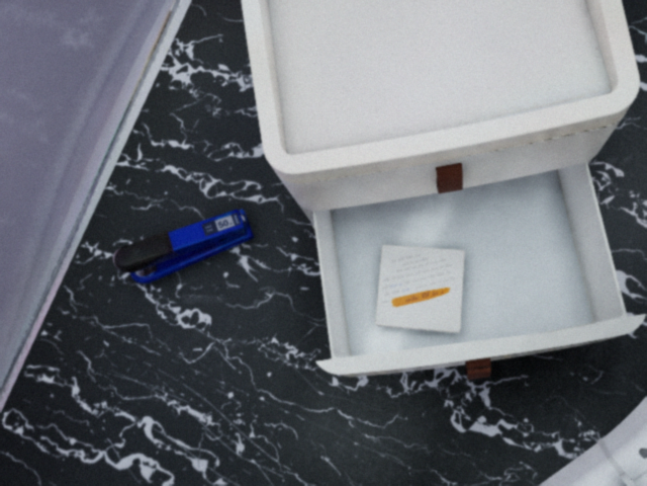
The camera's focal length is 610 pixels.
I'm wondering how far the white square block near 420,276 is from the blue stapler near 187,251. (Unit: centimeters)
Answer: Around 27.6cm.
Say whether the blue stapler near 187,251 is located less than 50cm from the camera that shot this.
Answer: No
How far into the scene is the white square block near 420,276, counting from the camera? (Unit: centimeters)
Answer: I'd say 57.4cm.
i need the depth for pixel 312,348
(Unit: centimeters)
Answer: Depth: 67.5cm.
